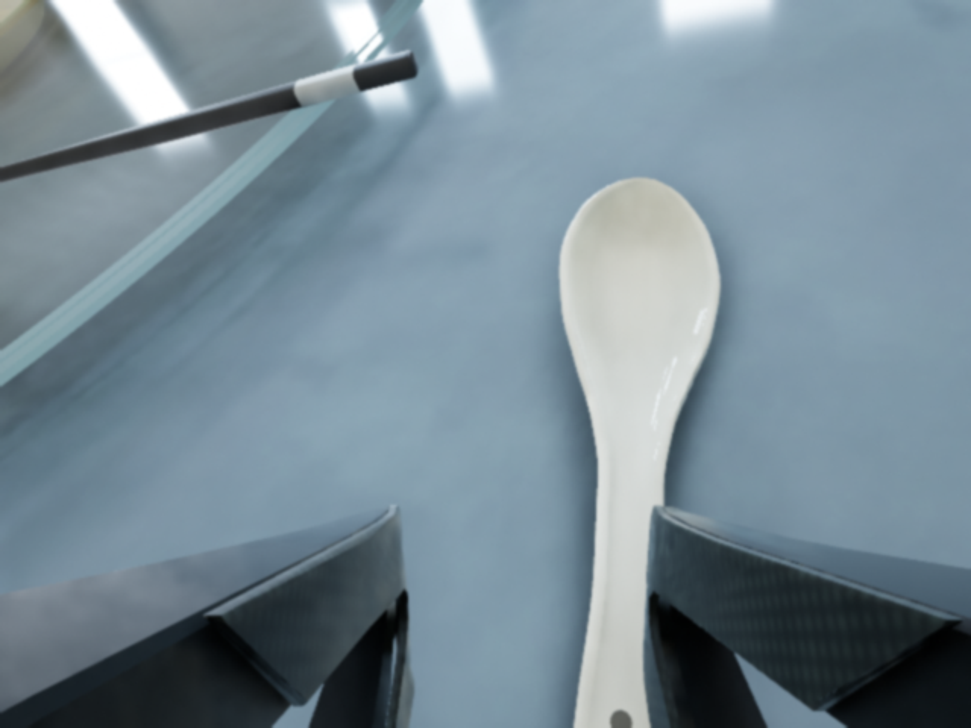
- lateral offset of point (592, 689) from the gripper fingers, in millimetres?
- right by 15mm
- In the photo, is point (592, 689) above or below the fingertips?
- below
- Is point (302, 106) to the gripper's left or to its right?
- left
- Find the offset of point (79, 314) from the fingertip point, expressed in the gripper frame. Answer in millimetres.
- left by 127mm, up by 5mm, forward by 133mm
